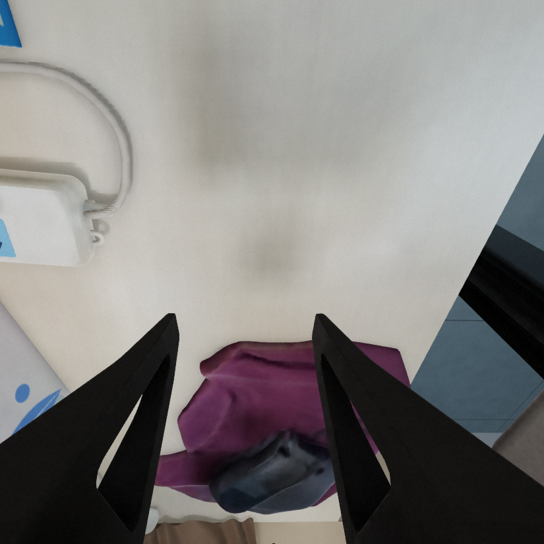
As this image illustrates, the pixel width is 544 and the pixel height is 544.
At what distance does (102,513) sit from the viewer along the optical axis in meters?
0.062

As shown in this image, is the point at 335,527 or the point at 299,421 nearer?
the point at 299,421

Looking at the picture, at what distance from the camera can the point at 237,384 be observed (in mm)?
354

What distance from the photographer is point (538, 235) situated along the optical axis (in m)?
1.206

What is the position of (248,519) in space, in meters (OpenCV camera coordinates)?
(-0.053, 0.495, 0.609)

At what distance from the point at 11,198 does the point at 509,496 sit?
0.898ft

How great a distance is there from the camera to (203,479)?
463mm

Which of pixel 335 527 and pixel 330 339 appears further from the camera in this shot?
pixel 335 527

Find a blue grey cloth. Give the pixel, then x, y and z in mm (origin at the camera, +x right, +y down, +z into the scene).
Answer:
[255, 479], at (-28, 297, 434)

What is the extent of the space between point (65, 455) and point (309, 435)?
448 millimetres

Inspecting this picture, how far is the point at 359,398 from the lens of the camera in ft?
0.254

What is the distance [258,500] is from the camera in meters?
0.444

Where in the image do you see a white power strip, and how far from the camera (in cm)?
[14,213], 19.3 cm

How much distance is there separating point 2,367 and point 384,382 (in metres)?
0.356

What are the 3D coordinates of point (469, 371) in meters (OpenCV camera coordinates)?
(1.017, 0.514, 1.659)

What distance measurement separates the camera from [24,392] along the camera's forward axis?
11.38 inches

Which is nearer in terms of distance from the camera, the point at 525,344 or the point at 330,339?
the point at 330,339

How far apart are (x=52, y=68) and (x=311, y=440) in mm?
507

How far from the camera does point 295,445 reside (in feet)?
1.405

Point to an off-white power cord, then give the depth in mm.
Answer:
(115,207), 211 mm
